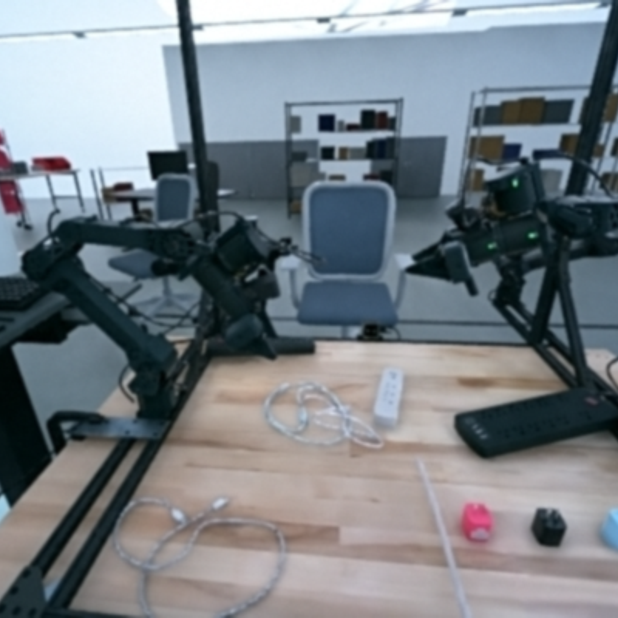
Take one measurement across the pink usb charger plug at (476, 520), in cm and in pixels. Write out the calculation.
Actual size ≈ 5.7 cm
Endpoints: (476, 503), (476, 542)
Apparent size = 542 − 503 = 39 px
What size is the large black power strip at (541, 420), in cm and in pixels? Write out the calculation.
Actual size ≈ 30.1 cm
Endpoints: (460, 438), (613, 405)
Apparent size = √((613 − 460)² + (438 − 405)²) = 157 px
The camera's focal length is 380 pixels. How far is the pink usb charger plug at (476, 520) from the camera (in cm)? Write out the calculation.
Distance from the camera = focal length × actual size / apparent size = 380 × 5.7 / 39 = 55.5 cm
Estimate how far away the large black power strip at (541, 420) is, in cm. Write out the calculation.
Distance from the camera = focal length × actual size / apparent size = 380 × 30.1 / 157 = 72.9 cm
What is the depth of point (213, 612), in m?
0.47
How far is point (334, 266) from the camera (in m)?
2.26
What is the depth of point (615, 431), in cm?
71.9
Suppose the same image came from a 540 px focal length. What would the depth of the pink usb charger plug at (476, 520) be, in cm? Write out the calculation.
Distance from the camera = focal length × actual size / apparent size = 540 × 5.7 / 39 = 78.9 cm
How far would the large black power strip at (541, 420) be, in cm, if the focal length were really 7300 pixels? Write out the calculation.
Distance from the camera = focal length × actual size / apparent size = 7300 × 30.1 / 157 = 1399.6 cm
